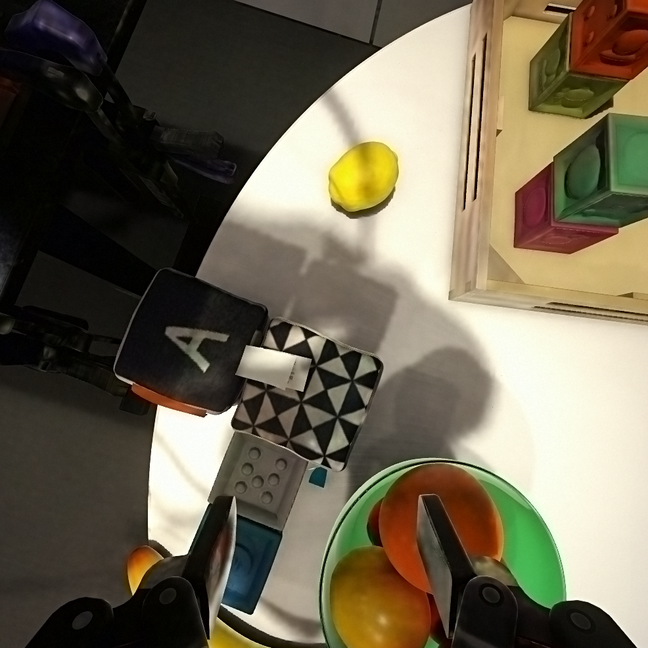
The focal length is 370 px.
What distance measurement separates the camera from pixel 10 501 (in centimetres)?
96.4

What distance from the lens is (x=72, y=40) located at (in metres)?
0.25

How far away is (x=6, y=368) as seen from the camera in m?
1.00

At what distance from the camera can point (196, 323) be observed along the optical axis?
237 mm

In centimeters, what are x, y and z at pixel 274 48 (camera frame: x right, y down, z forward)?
(-15.4, -85.3, 114.8)

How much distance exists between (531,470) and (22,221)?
46.3cm

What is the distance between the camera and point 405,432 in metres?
0.32

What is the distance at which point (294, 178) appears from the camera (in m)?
0.34

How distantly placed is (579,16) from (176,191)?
0.44 meters

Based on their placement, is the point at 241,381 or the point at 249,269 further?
the point at 249,269

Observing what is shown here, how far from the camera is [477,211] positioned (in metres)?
0.29

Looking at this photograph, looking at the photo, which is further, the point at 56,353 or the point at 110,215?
the point at 110,215

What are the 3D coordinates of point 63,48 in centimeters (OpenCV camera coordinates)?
(-18.6, -19.6, 26.3)

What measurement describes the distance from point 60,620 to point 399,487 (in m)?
0.18

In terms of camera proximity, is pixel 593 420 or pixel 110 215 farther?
pixel 110 215

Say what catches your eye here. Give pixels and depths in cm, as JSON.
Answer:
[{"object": "magenta cube", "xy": [538, 203], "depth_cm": 30.7}, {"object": "black block", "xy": [212, 356], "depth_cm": 23.5}, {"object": "green cube", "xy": [585, 184], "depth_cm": 25.7}, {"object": "yellow fruit", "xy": [347, 178], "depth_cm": 29.1}]

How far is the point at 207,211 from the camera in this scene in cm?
98.0

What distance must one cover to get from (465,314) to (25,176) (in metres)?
0.38
